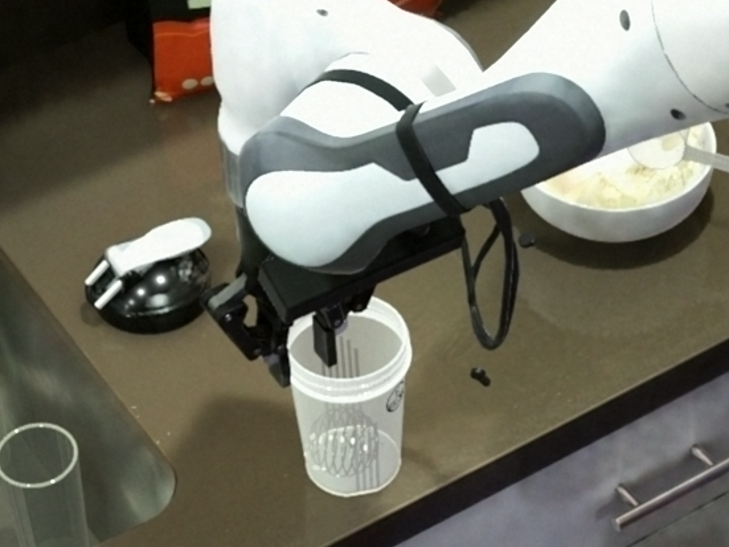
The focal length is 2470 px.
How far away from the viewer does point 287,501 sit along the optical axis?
5.966ft

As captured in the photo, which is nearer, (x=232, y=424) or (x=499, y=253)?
(x=232, y=424)

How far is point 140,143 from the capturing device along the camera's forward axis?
2114mm

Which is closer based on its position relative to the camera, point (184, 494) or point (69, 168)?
point (184, 494)

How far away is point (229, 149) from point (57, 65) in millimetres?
663

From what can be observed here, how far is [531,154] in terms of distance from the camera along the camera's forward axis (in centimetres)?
133.2

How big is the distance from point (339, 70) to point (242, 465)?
46.8cm

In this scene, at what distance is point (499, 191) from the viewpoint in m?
1.358

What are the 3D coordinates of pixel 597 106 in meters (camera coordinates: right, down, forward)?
(0.124, -0.089, 1.311)

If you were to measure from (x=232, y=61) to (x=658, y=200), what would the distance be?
55.4 centimetres

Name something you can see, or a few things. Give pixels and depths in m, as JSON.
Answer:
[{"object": "black shaker lid", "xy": [162, 276], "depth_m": 1.941}, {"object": "drinking glass", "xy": [46, 543], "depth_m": 2.018}]

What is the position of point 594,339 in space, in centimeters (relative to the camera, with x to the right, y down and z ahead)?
(18.0, 5.2, 192.5)

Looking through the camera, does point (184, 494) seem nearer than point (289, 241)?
No

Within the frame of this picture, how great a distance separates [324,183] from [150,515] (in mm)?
615

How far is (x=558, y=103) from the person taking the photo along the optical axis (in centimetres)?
130.8

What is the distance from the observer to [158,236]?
1.956 metres

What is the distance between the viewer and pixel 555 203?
1946mm

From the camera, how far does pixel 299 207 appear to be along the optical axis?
141.9cm
